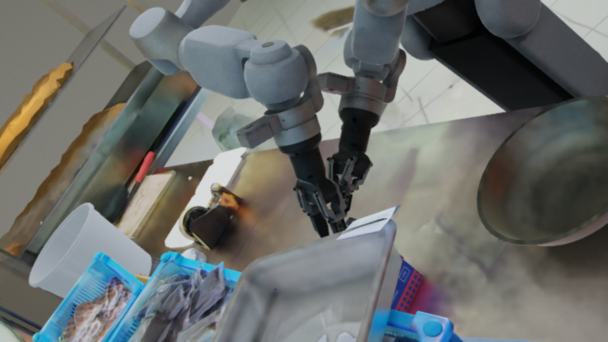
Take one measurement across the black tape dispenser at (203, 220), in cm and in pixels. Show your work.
Real size ≈ 15.7 cm
Edges: (191, 239), (225, 188)
Size in pixels = √((225 - 191)² + (239 - 188)²) = 61 px
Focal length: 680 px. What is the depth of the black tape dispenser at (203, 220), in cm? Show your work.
Distance from the camera = focal length × real size / size in pixels = 680 × 15.7 / 61 = 175.0 cm
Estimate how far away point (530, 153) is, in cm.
105.3
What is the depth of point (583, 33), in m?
2.555
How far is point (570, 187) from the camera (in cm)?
98.2
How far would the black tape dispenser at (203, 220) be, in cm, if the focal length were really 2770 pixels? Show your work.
Distance from the camera = focal length × real size / size in pixels = 2770 × 15.7 / 61 = 712.9 cm
